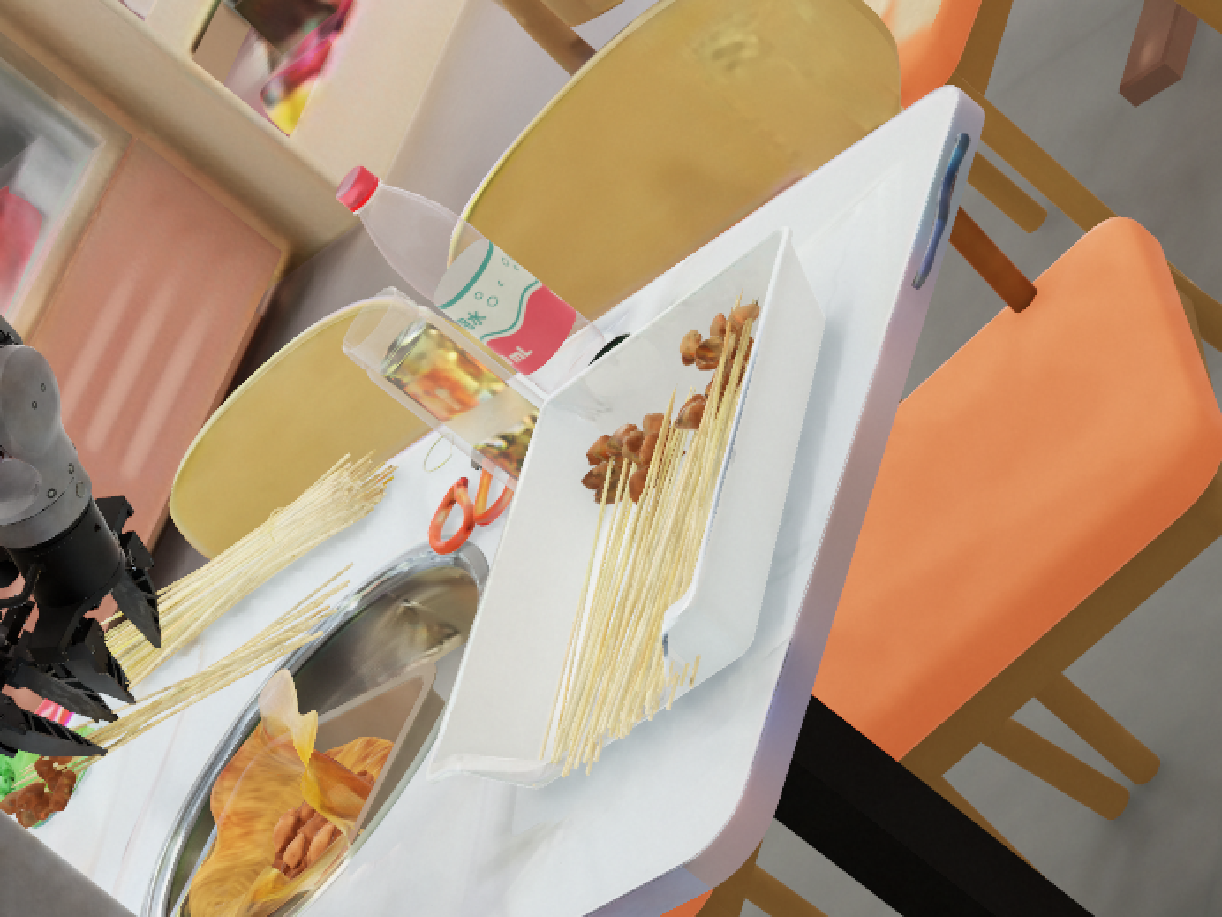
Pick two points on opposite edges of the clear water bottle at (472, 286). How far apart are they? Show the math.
Physical size: about 6.1 cm
Endpoints: (449, 316), (501, 251)
Size in the image = sqrt((501 - 449)^2 + (316 - 251)^2) = 83 px
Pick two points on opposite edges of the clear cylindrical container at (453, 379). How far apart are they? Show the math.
Physical size: about 6.5 cm
Endpoints: (422, 420), (478, 348)
Size in the image = sqrt((478 - 422)^2 + (420 - 348)^2) = 91 px
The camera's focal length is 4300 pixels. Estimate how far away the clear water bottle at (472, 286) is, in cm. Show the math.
Depth = focal length * physical size / size in the image = 4300 * 6.1 / 83 = 316.0 cm
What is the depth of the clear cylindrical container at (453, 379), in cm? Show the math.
Depth = focal length * physical size / size in the image = 4300 * 6.5 / 91 = 307.1 cm
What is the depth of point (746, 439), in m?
2.735
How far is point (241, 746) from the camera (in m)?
3.320
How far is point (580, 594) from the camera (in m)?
2.921
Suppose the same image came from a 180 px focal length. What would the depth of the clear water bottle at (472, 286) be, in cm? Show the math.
Depth = focal length * physical size / size in the image = 180 * 6.1 / 83 = 13.2 cm
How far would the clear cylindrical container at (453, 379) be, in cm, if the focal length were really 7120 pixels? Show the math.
Depth = focal length * physical size / size in the image = 7120 * 6.5 / 91 = 508.6 cm
